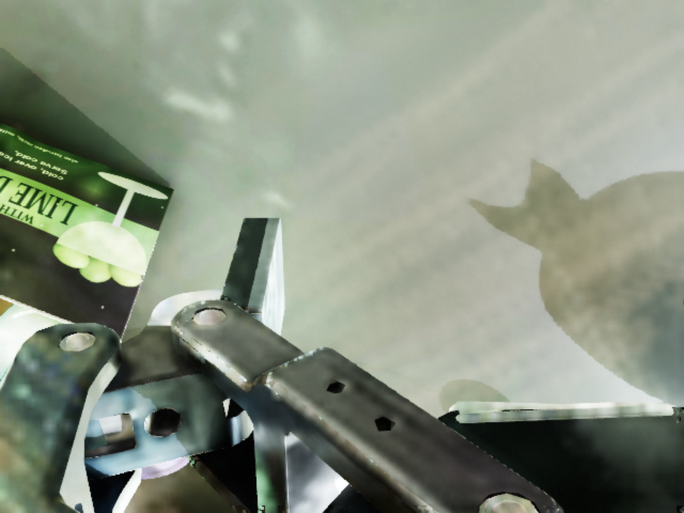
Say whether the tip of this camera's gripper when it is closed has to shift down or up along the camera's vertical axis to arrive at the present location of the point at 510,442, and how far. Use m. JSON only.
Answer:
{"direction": "down", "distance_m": 0.028}

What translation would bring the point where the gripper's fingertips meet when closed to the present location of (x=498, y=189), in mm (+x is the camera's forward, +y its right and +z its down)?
(211, 47, -28)

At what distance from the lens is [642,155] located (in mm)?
374

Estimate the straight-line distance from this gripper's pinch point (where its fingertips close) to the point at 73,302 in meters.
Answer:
0.181

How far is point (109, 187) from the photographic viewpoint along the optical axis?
0.362 metres

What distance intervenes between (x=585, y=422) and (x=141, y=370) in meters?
0.063

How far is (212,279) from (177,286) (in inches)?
0.77

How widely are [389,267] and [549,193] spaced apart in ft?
0.295

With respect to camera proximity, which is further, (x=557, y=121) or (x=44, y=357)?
(x=557, y=121)

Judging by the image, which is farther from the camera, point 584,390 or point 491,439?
point 584,390

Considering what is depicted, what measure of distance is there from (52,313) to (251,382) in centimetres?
20.7

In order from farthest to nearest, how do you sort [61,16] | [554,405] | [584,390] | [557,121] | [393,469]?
[584,390], [557,121], [61,16], [554,405], [393,469]

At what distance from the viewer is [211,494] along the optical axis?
0.515 metres

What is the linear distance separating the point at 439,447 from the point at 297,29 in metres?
0.283

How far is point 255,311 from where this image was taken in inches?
4.92

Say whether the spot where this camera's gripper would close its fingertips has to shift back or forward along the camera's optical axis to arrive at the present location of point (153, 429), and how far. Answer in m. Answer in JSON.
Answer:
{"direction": "back", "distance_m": 0.057}

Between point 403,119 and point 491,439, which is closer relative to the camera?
point 491,439

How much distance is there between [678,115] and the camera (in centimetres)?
36.3

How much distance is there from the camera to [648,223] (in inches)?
15.60

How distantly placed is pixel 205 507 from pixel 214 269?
0.646ft

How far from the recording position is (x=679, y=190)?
38.5cm

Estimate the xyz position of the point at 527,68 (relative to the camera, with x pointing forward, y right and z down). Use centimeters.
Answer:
(35.0, 8.3, -8.4)

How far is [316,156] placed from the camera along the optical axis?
37.5cm

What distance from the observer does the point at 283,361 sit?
0.350 ft

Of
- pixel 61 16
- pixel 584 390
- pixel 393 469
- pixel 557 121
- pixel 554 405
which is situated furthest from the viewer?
pixel 584 390

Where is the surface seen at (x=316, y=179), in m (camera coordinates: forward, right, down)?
(0.382, -0.012, -0.038)

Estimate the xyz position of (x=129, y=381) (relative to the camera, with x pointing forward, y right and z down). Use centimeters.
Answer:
(11.3, -3.1, 1.8)
